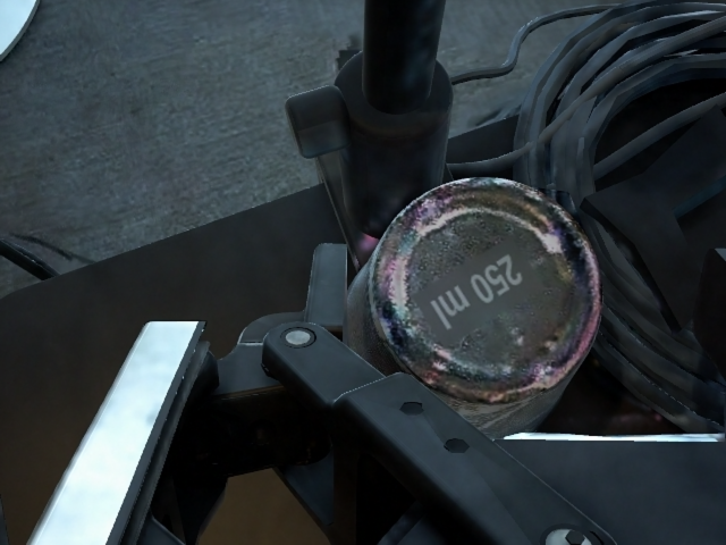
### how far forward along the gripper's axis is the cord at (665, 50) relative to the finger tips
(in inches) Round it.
5

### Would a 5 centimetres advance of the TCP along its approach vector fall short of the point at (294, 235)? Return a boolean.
True

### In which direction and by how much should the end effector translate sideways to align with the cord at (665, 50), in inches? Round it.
right: 3

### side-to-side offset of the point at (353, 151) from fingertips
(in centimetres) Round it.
left: 4

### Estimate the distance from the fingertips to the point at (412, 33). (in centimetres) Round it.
6

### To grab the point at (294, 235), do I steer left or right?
left

